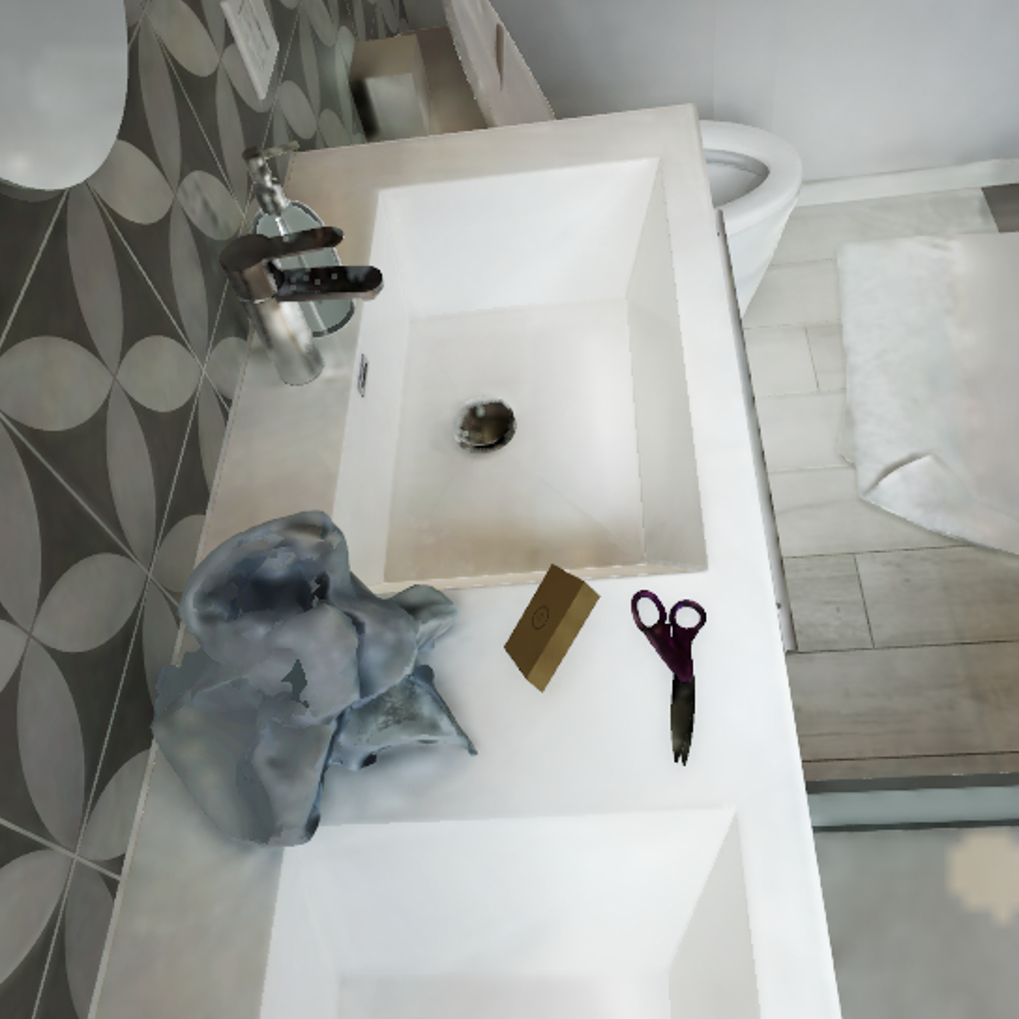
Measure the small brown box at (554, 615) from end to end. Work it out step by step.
Actual span ~ 8.3 cm
Opposite edges: (521, 672), (577, 577)
Span in pixels = sqrt((577 - 521)**2 + (672 - 577)**2) = 110 px
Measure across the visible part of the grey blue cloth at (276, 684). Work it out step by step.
Actual span ~ 24.5 cm
Opposite edges: (159, 746), (447, 597)
Span in pixels = sqrt((447 - 159)**2 + (746 - 597)**2) = 324 px
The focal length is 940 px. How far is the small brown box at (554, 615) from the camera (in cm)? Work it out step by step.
Distance from the camera = focal length * actual span / span in pixels = 940 * 8.3 / 110 = 70.9 cm
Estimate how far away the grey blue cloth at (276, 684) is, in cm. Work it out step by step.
Distance from the camera = focal length * actual span / span in pixels = 940 * 24.5 / 324 = 71.1 cm
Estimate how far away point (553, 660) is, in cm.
70.2
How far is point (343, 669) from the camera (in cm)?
66.2
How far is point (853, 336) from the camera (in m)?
2.035
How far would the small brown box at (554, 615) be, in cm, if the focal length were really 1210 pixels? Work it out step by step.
Distance from the camera = focal length * actual span / span in pixels = 1210 * 8.3 / 110 = 91.3 cm
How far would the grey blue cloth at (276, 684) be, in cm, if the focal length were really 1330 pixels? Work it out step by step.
Distance from the camera = focal length * actual span / span in pixels = 1330 * 24.5 / 324 = 100.6 cm
